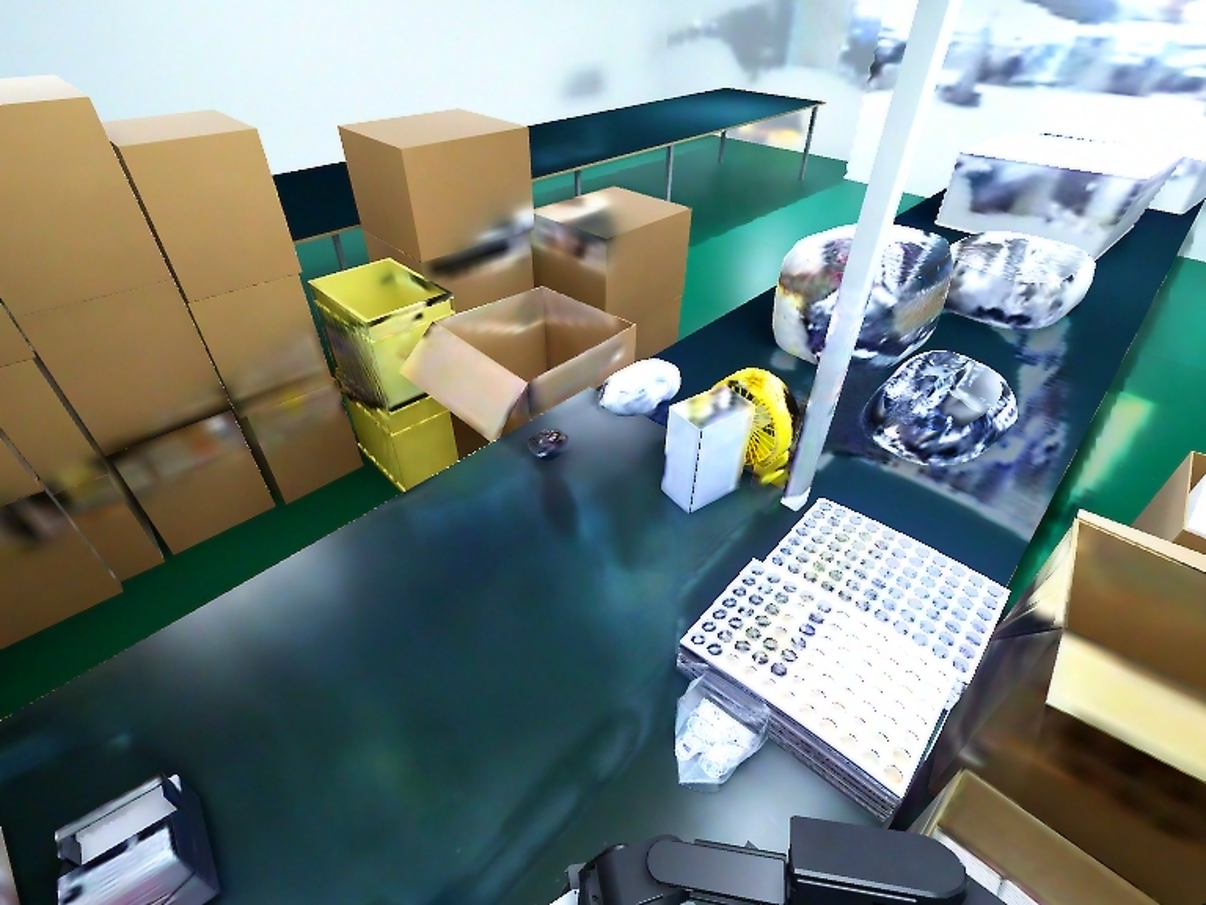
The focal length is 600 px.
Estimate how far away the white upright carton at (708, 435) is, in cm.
146.6
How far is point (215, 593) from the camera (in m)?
2.18
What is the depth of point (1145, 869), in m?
1.38
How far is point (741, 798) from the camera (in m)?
0.97
